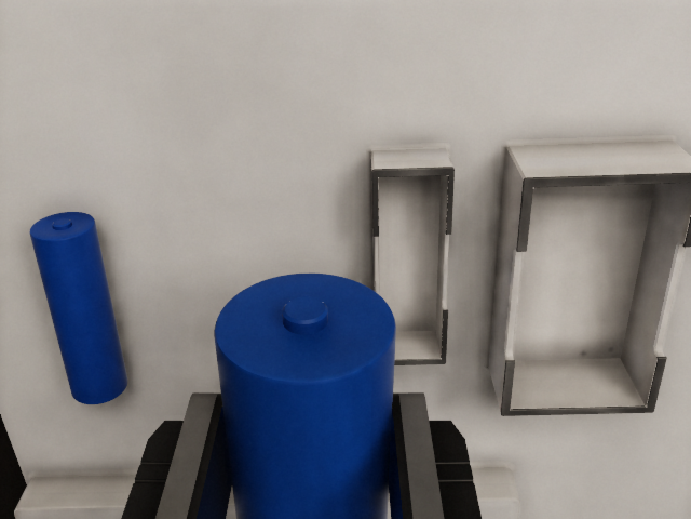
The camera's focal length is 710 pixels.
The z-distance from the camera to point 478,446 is 21.3 cm.
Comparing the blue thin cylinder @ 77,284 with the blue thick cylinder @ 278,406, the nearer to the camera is the blue thick cylinder.
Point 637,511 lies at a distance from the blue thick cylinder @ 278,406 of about 16.1 cm.
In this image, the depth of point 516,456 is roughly 21.5 cm.
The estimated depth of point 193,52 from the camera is 15.5 cm.
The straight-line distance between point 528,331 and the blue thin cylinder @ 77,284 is 11.7 cm.
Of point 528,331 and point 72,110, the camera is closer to point 72,110.
